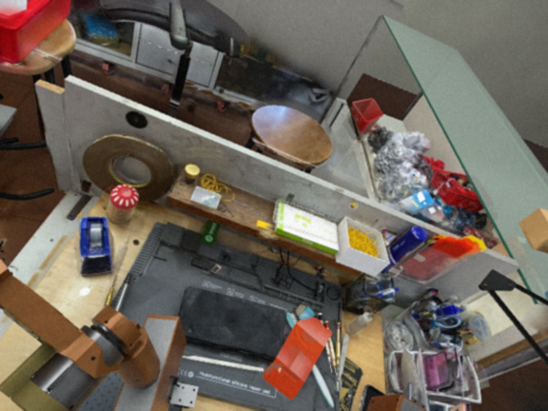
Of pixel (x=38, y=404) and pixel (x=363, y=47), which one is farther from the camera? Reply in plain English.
Looks like pixel (x=363, y=47).
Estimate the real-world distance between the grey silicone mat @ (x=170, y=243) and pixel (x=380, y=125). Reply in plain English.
roughly 61.8in
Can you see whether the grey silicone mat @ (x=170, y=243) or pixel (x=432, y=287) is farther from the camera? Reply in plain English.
pixel (x=432, y=287)
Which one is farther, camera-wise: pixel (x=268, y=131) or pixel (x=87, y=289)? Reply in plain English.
That's pixel (x=268, y=131).
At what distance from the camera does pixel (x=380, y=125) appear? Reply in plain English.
About 79.6in from the camera.
